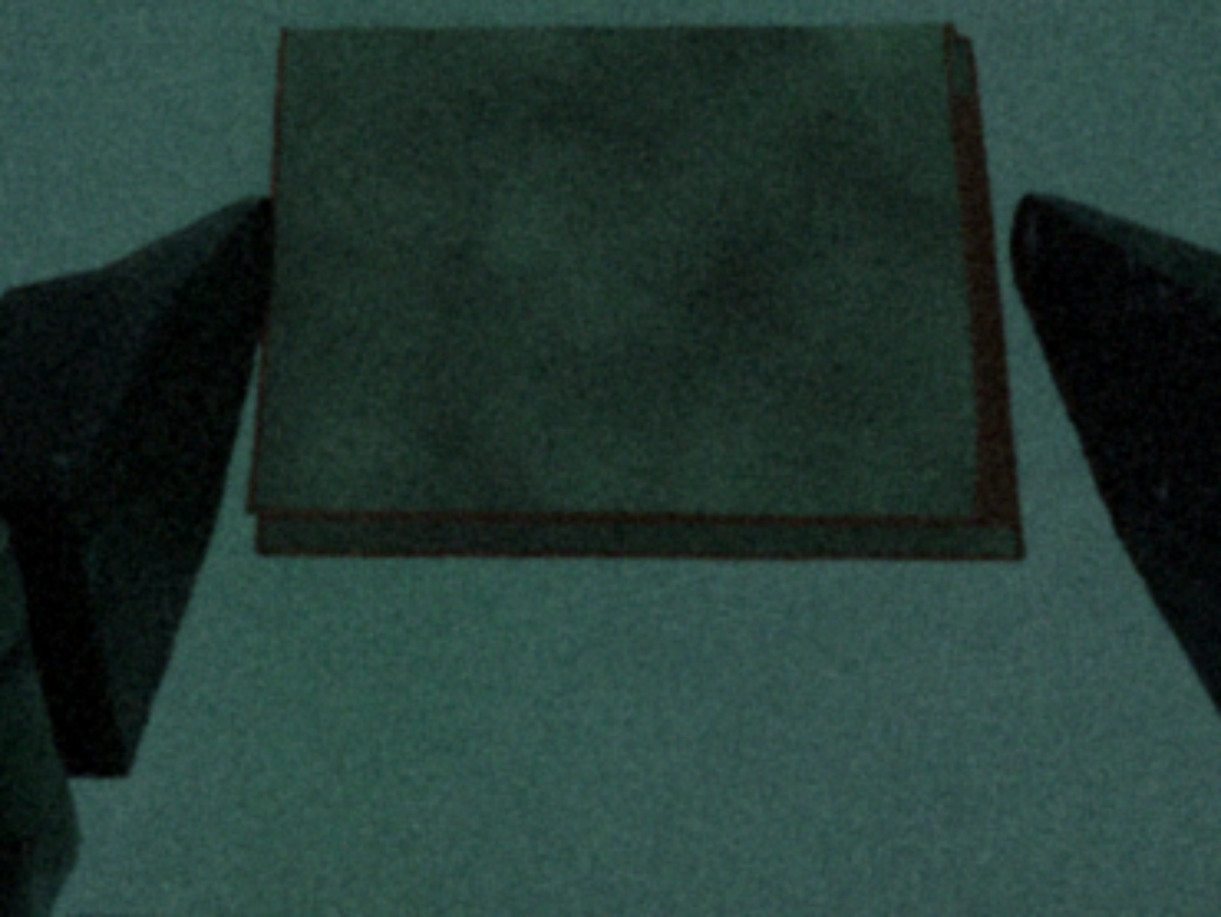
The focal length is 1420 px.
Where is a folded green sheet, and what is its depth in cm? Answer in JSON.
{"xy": [622, 206], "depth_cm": 13.1}
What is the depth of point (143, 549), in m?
0.09
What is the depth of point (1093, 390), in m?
0.11
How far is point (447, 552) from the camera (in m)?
0.13
